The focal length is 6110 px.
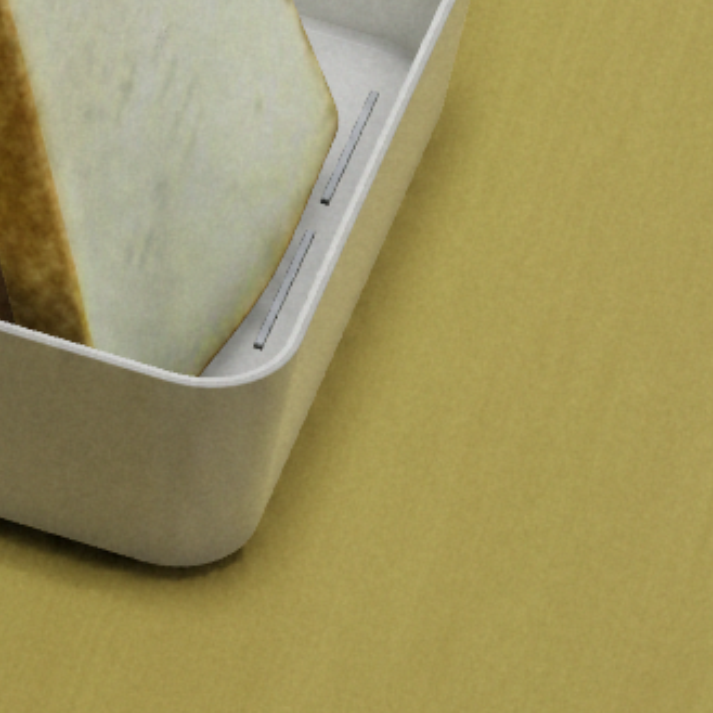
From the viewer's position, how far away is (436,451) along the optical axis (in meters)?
1.098

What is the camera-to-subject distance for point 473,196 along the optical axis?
114.9cm

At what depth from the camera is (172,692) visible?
1047mm

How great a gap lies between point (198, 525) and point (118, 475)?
1.7cm

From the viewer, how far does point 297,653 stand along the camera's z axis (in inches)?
41.65

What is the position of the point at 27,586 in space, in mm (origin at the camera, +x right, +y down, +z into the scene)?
(-57, 40, 1061)

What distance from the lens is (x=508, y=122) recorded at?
116.6cm

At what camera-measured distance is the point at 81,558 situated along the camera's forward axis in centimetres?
106.8

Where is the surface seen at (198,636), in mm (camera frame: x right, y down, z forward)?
(-27, 48, 1058)

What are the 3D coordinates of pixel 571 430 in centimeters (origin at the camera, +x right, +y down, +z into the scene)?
(3.9, 1.3, 110.7)

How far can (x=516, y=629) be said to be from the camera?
106.9 cm

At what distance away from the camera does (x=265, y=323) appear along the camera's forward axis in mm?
1110

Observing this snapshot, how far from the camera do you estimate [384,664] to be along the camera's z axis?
105.9 centimetres
